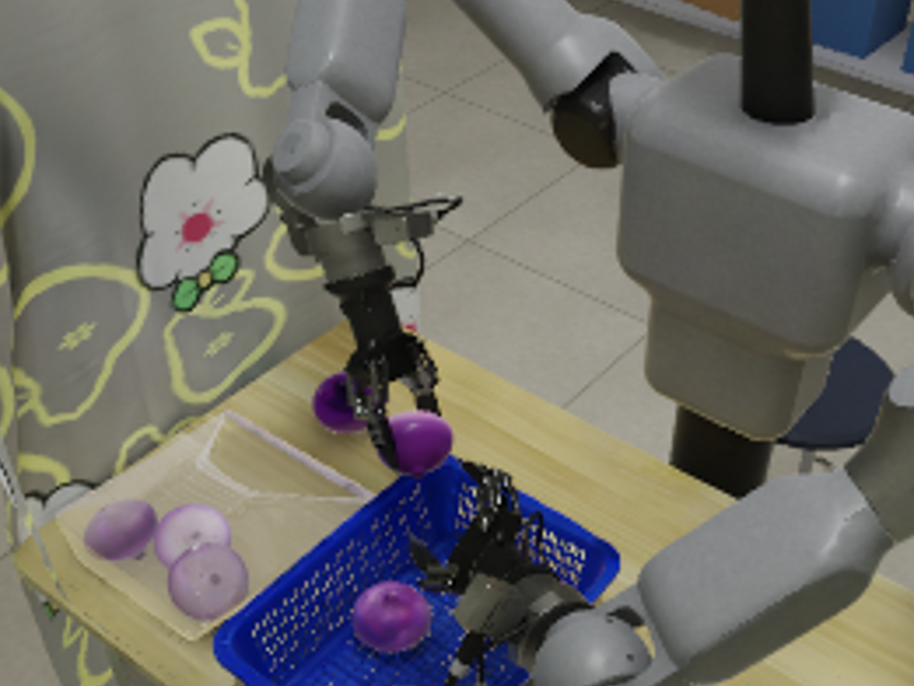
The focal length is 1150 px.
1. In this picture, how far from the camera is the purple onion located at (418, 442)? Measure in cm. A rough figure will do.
113
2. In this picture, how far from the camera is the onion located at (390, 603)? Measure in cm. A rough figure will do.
117
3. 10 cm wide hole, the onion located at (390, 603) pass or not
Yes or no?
yes
